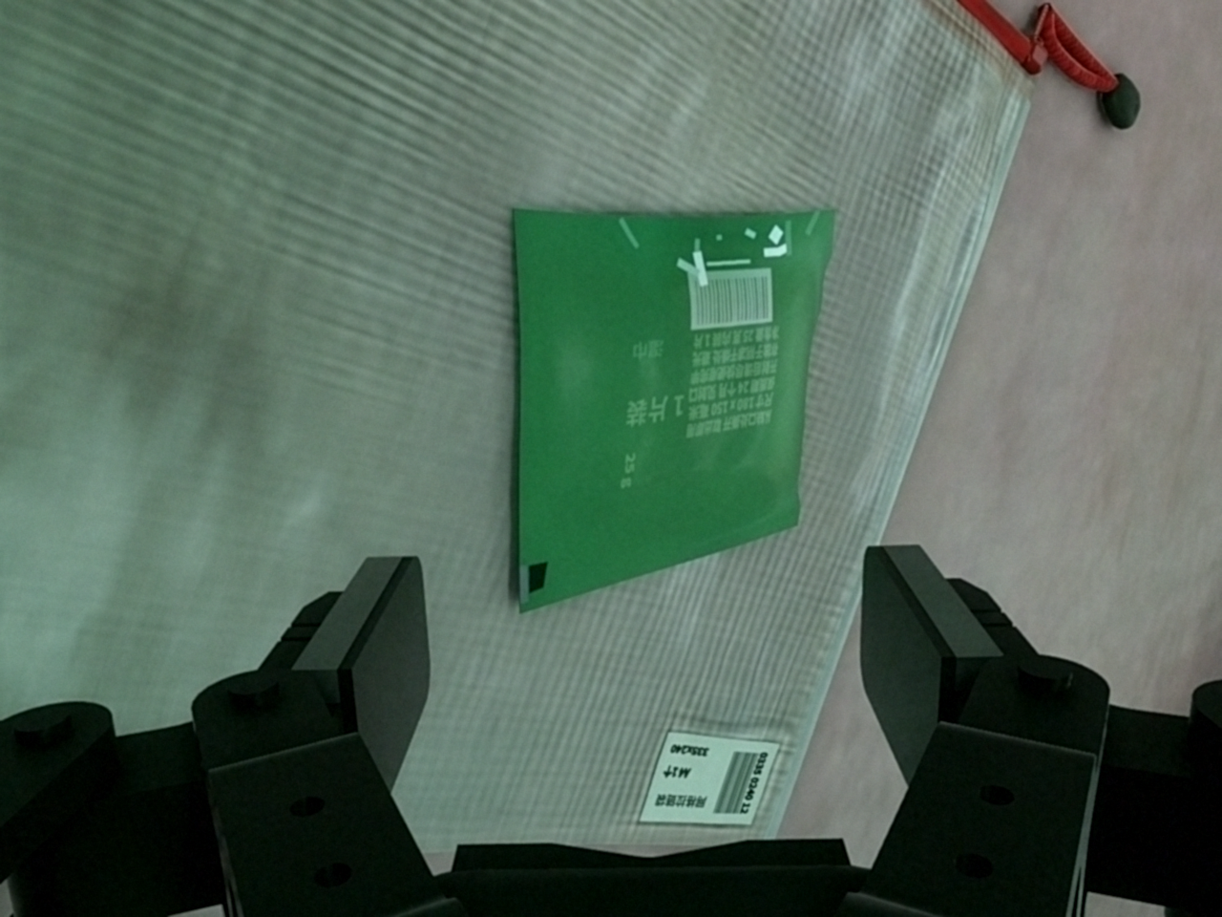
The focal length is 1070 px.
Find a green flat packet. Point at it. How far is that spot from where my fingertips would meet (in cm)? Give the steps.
Where the fingertips would meet: pixel (643, 617), depth ~ 15.2 cm
Green flat packet: pixel (610, 395), depth ~ 23.1 cm
Forward = object depth - fingertip depth = 23.1 - 15.2 = 7.9 cm
Right of the fingertips ~ -0.5 cm
Down from the fingertips ~ -3.6 cm
Distance = sqrt(forward**2 + right**2 + down**2) = sqrt(7.9**2 + (-0.5)**2 + (-3.6)**2) = 8.7 cm
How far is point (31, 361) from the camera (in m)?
0.167
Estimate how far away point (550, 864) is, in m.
0.084
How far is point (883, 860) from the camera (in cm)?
7.2
